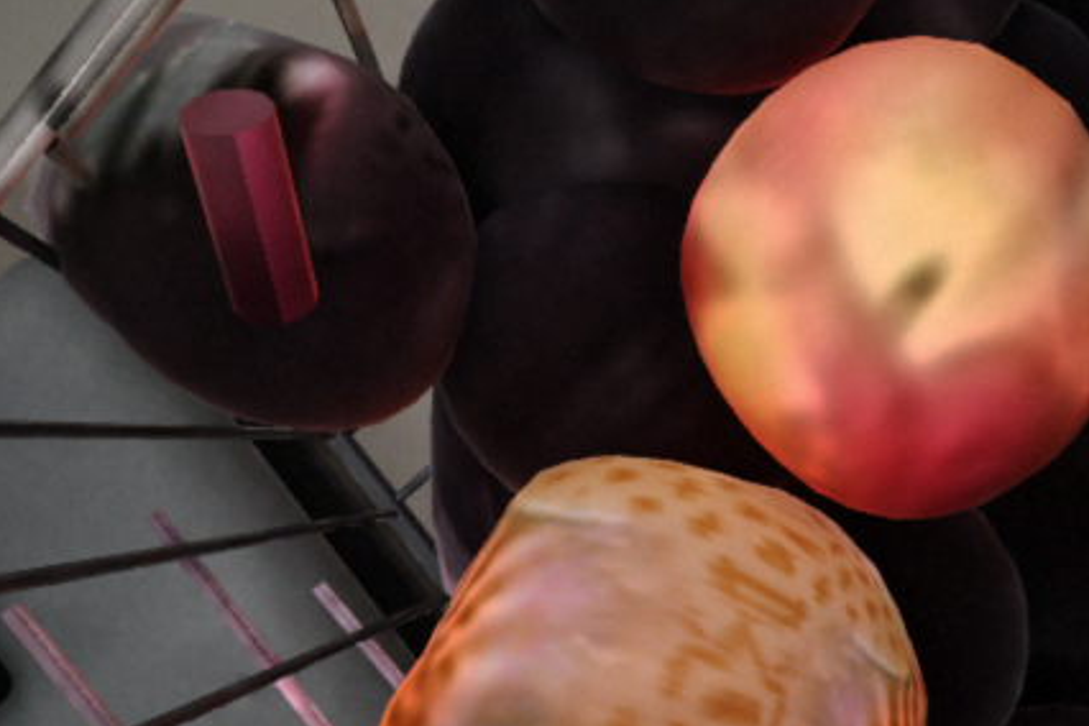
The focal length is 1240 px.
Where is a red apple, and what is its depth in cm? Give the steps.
Pixel: (942, 323)
Endpoints: (786, 84), (1041, 467)
Span in the image = √((1041 - 786)² + (467 - 84)²) = 460 px
Real span ≈ 7.2 cm
Distance = focal length × real span / span in the image = 1240 × 7.2 / 460 = 19.4 cm
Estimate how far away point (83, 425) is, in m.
0.253
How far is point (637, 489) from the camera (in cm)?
18.6
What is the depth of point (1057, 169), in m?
0.185
